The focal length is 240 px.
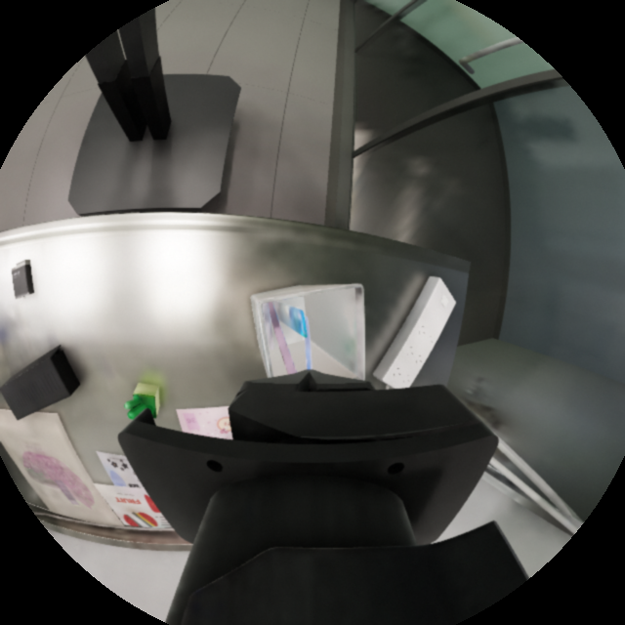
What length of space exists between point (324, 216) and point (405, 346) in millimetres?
944

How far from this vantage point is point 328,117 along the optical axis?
100.1cm

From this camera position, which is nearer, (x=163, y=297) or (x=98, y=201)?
(x=163, y=297)

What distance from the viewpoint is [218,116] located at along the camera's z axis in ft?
1.979

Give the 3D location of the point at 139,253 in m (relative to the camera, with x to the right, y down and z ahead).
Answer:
(-0.189, -0.064, 0.204)

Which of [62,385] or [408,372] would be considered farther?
[408,372]

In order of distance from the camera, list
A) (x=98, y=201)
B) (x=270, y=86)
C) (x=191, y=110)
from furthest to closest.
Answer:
(x=270, y=86), (x=191, y=110), (x=98, y=201)

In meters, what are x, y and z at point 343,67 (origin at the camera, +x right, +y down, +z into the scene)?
(0.199, -1.586, 0.936)

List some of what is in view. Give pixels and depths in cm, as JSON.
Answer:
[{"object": "white power strip", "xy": [421, 331], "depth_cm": 36.0}, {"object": "black glasses case", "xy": [53, 375], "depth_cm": 14.7}]

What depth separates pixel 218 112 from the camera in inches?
23.54

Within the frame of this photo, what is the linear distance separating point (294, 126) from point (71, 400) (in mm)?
1335

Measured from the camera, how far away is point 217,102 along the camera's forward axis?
582mm

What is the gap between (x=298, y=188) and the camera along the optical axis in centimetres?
103.7

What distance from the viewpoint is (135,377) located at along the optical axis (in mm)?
224

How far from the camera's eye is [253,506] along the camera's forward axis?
34 millimetres

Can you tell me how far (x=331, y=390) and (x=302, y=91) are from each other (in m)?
1.500

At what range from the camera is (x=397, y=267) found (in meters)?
0.350

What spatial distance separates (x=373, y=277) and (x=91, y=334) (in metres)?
0.385
